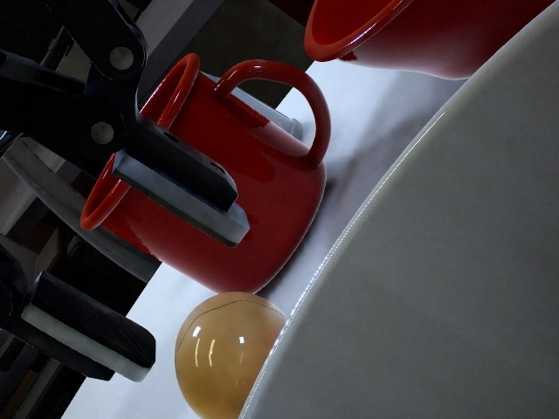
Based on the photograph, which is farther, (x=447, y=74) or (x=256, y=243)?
(x=256, y=243)

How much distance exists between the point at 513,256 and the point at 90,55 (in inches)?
5.99

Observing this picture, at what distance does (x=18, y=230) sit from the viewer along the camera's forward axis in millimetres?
2042

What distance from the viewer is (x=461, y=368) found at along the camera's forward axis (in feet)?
0.348

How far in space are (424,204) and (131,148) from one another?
155mm

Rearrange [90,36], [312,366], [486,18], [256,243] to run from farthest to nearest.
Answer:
[256,243]
[486,18]
[90,36]
[312,366]

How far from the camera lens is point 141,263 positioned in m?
1.475

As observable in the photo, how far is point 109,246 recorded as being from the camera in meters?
1.424

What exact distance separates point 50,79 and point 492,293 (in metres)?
0.174

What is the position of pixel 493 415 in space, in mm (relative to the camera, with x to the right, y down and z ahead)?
(23, 22, 108)

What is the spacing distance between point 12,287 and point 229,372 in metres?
0.090

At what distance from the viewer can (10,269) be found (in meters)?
0.260

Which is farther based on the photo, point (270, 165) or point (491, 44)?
point (270, 165)

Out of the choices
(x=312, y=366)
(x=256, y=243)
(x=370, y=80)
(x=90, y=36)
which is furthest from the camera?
(x=370, y=80)

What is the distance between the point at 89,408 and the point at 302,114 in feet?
0.727

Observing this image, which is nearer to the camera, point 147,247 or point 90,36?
point 90,36

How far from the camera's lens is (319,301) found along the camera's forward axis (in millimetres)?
101

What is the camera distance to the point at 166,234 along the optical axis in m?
0.425

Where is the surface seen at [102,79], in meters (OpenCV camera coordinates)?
(-0.042, -0.031, 0.240)

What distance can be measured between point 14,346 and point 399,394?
1743 millimetres

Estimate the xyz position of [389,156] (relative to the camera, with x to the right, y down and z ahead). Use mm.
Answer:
(44, -21, 402)

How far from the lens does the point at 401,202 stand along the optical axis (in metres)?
0.101

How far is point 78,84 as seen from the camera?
255 mm
